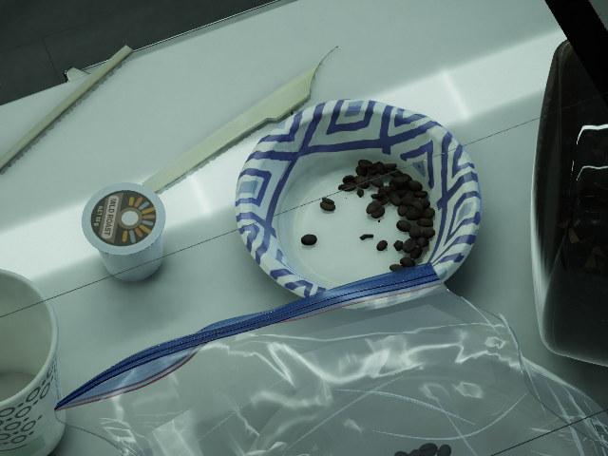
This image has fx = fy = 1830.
Need depth of the wooden stir sticks at (34, 133) from the camera. I need it in cm. A rough figure will do. Reply in plain English.
Roughly 120 cm from the viewpoint.
please estimate depth for the surface at (7, 332)
I need it in cm. A rough figure will do. Reply in plain English.
That's 107 cm.
As seen in the photo, which lies farther from the camera: the white coffee pod at (113, 215) or the surface at (85, 52)? Reply in plain English.
Probably the surface at (85, 52).
Camera-wise, the surface at (27, 304) or the surface at (353, 89), which is closer? Reply in plain English.
The surface at (27, 304) is closer.
How far from the camera would you say the wooden knife at (205, 151) is in cm? A rough figure will do. Reply in plain English.
119 cm from the camera.
What's the spatial distance between the wooden knife at (205, 151) and the wooden stir sticks at (34, 133) in cm? A rough figure will do. Reply in plain English.
11 cm or so.
